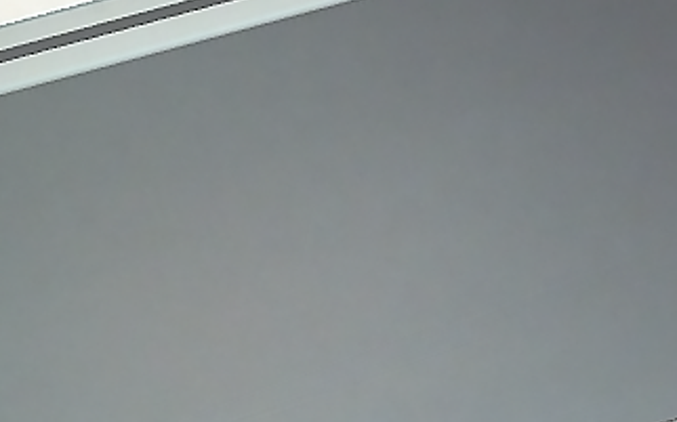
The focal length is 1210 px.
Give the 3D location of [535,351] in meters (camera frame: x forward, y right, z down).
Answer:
(0.430, 0.069, 0.050)

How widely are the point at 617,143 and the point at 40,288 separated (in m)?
0.157

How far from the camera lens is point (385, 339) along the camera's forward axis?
1.275 feet

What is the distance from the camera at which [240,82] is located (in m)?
0.267

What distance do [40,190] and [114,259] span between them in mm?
38

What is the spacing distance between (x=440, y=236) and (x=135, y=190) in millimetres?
98

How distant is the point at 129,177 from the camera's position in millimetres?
282

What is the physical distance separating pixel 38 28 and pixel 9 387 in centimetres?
13.1

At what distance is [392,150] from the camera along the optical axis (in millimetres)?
304

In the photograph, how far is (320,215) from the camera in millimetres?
319

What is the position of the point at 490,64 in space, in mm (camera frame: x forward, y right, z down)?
(288, 35, -33)

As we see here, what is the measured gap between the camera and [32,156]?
0.265 metres

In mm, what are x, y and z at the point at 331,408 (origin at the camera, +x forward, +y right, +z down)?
(421, -3, 69)

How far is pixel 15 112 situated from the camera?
25.2cm

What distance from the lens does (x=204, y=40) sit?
0.253 m

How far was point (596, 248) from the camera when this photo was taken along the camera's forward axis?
14.90 inches
